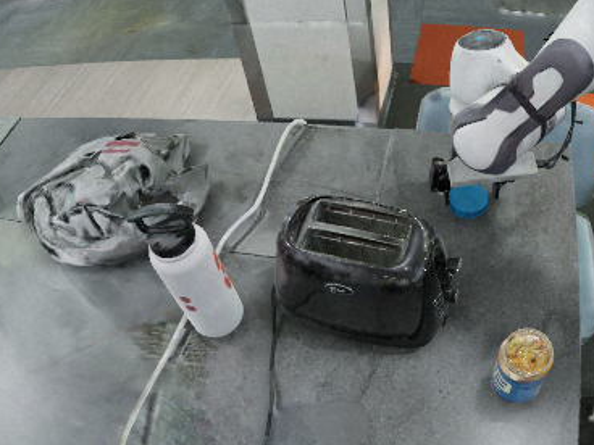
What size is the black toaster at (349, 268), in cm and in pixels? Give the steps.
True span ≈ 27.7 cm
Opposite edges: (274, 253), (458, 290)
Span in the image = √((458 - 274)² + (290 - 253)²) = 188 px
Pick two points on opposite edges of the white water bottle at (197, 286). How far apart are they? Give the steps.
True span ≈ 8.8 cm
Opposite edges: (175, 301), (224, 269)
Span in the image = √((224 - 175)² + (301 - 269)²) = 59 px
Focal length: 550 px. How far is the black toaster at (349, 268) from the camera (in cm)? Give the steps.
Distance = focal length · true span / span in the image = 550 · 27.7 / 188 = 81.0 cm
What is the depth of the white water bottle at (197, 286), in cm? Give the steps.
Distance = focal length · true span / span in the image = 550 · 8.8 / 59 = 82.0 cm
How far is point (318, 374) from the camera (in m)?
0.819
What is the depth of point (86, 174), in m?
1.021
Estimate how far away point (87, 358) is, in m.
0.854
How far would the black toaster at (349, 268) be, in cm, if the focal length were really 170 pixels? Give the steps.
Distance = focal length · true span / span in the image = 170 · 27.7 / 188 = 25.0 cm
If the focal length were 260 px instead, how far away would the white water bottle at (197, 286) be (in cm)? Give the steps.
Distance = focal length · true span / span in the image = 260 · 8.8 / 59 = 38.8 cm
